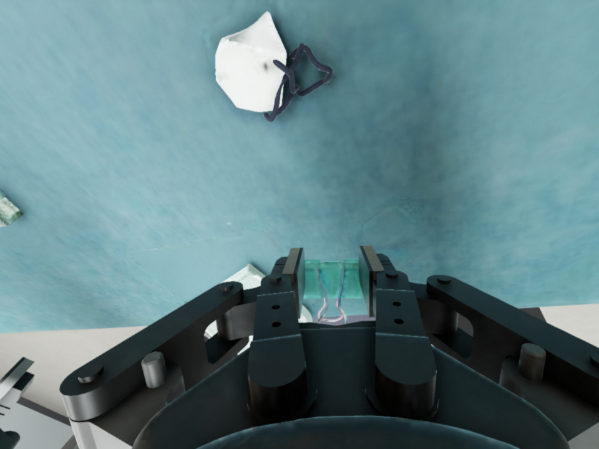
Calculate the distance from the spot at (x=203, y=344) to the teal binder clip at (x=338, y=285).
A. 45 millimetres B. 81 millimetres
B. 81 millimetres
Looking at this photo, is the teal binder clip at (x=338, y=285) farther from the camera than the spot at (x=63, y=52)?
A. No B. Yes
A. No
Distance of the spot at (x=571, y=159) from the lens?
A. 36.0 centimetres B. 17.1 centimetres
B. 17.1 centimetres
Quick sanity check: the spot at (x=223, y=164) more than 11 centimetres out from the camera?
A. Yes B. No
A. Yes
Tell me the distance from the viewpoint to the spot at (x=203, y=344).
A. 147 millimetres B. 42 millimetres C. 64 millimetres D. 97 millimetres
D. 97 millimetres
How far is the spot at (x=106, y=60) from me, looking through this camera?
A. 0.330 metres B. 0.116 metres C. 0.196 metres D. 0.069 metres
C. 0.196 metres
